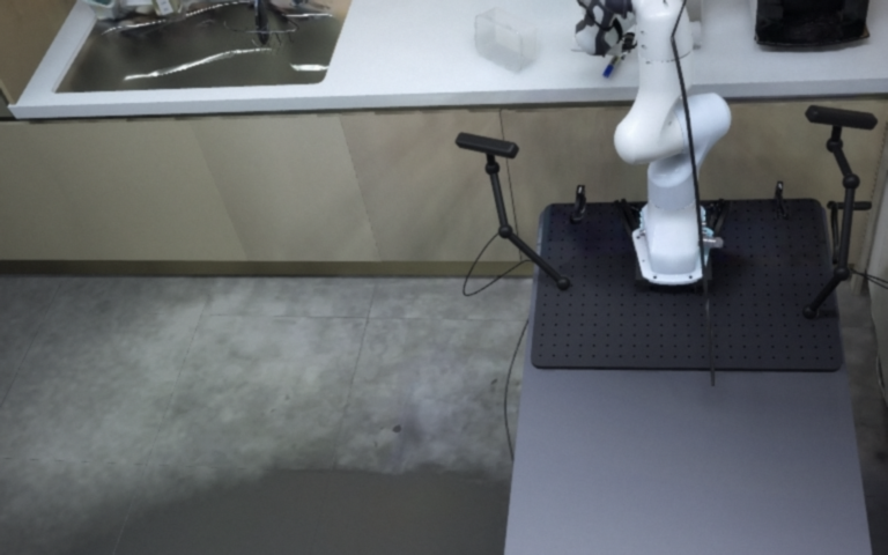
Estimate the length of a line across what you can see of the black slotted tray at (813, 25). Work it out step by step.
Physical size ≈ 13.7 cm
Edges: (784, 28), (838, 24)
Apparent size = sqrt((838 - 784)^2 + (28 - 24)^2) = 54 px
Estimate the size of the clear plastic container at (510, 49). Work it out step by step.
Physical size ≈ 19.5 cm
Edges: (474, 23), (536, 54)
Apparent size = sqrt((536 - 474)^2 + (54 - 23)^2) = 69 px
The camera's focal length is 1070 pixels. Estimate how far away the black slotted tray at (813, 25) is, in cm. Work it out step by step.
Depth = focal length * physical size / apparent size = 1070 * 13.7 / 54 = 271.5 cm
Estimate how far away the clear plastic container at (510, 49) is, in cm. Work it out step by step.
Depth = focal length * physical size / apparent size = 1070 * 19.5 / 69 = 302.4 cm
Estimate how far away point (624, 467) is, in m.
2.219
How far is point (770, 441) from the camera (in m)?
2.207
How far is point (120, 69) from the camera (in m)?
3.522
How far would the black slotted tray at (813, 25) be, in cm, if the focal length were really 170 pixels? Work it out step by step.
Depth = focal length * physical size / apparent size = 170 * 13.7 / 54 = 43.1 cm
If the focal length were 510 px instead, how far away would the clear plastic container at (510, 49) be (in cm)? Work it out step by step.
Depth = focal length * physical size / apparent size = 510 * 19.5 / 69 = 144.1 cm
